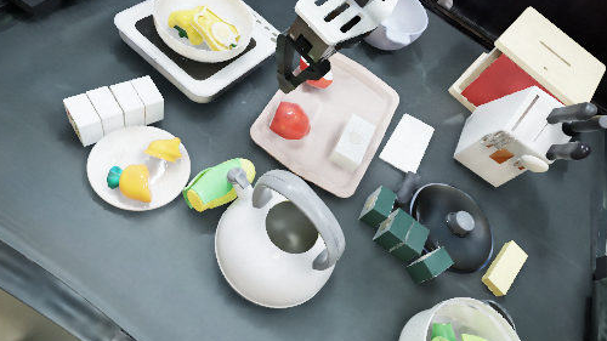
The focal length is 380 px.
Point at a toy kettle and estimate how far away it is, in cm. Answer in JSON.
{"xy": [296, 232], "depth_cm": 42.1}
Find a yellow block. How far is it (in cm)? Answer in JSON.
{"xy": [503, 277], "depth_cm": 46.3}
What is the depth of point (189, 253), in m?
0.38
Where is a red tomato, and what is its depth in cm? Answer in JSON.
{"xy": [288, 121], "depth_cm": 46.4}
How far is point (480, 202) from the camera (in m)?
0.53
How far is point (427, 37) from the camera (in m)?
0.68
